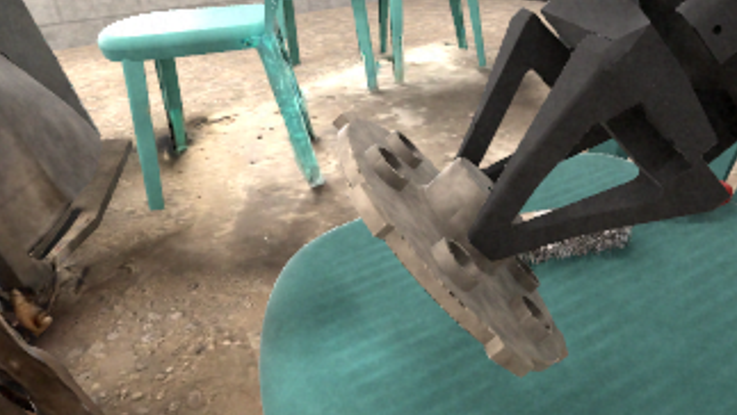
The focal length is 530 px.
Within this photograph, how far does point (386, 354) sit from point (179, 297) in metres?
0.798

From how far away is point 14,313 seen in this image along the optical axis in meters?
0.984

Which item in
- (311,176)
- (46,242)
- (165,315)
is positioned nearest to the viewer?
(165,315)

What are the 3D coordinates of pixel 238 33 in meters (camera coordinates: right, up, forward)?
(-0.285, 0.391, 1.197)

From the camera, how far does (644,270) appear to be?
35.6 centimetres

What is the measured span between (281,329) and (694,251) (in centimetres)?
29.4

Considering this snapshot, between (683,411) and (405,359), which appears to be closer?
(683,411)

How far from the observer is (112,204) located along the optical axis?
4.547ft

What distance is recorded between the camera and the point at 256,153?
161.3 centimetres

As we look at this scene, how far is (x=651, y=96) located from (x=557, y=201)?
1.032 ft

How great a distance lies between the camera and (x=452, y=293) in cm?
15.4

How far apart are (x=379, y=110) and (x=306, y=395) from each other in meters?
1.628

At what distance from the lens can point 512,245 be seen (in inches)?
7.21

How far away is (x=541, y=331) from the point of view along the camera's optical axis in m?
0.182

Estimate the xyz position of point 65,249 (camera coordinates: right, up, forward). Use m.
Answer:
(-0.627, -0.085, 1.170)

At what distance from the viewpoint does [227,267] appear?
109.6 cm

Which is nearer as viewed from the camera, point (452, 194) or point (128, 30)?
point (452, 194)
